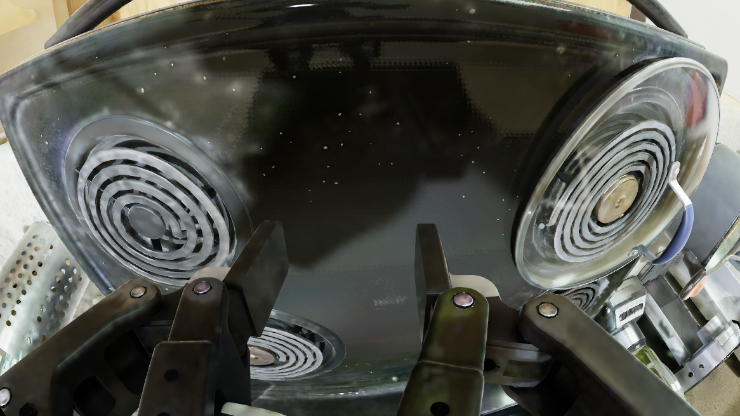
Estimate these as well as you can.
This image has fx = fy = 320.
With the gripper as reference, the glass lid at x=663, y=110 sits to the right.
Judging by the wrist camera, the tool tip reaches alignment with the glass lid at x=663, y=110 by moving up.
Lining the jaws up with the surface at x=273, y=41 requires a translation of 50 millimeters to the left and 78 millimeters up.
Aligning the claw with the surface at x=397, y=54 in the tool frame takes 19 millimeters to the right and 69 millimeters up.
The z-distance from the camera to the glass lid at x=663, y=110 is 189 millimeters.
